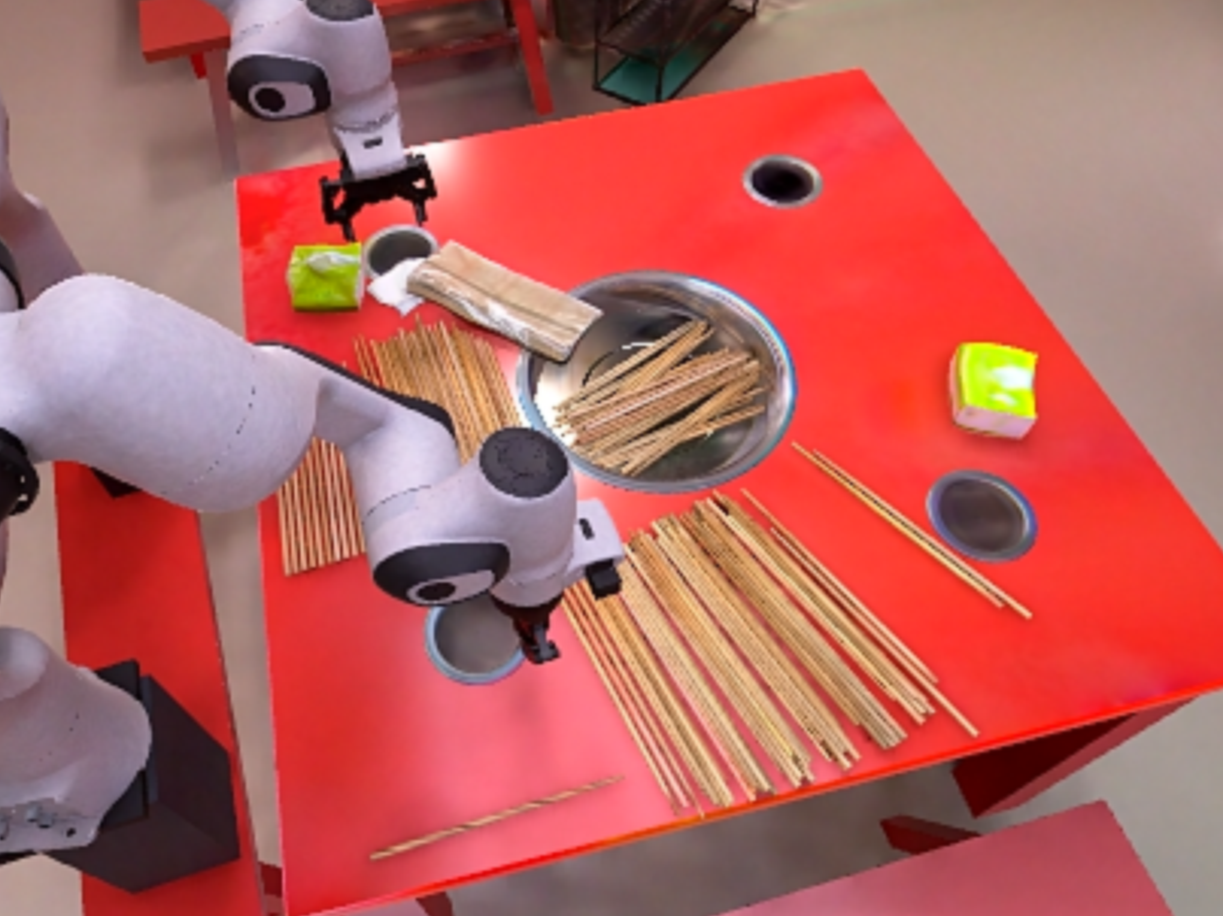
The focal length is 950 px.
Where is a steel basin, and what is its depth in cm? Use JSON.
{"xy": [635, 323], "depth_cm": 141.1}
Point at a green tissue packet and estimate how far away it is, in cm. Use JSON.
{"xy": [320, 289], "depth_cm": 135.2}
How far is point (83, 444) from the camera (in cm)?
51.3
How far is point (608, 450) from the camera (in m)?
1.268
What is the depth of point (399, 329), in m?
1.325
